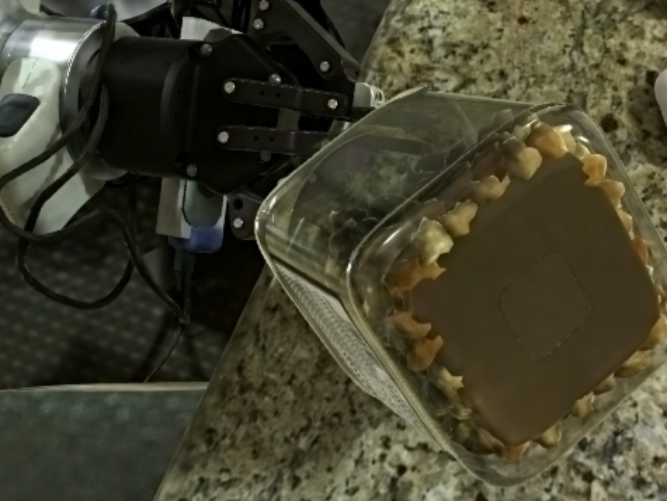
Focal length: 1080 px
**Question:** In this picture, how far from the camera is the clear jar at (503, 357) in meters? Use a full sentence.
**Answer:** The camera's distance to the clear jar at (503, 357) comes out to 0.399 m.

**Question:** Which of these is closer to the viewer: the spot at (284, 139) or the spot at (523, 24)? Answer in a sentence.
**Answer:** Comparing the spot at (284, 139) and the spot at (523, 24), the smaller distance from the camera belongs to the spot at (284, 139).

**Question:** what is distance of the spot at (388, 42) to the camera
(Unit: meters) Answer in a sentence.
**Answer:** Relative to the camera, the spot at (388, 42) sits at a depth of 0.675 m.

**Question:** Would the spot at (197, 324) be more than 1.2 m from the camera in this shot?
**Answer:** Yes

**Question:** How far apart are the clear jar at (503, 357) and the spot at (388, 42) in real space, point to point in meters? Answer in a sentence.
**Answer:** Going straight from the clear jar at (503, 357) to the spot at (388, 42) covers 0.324 m.

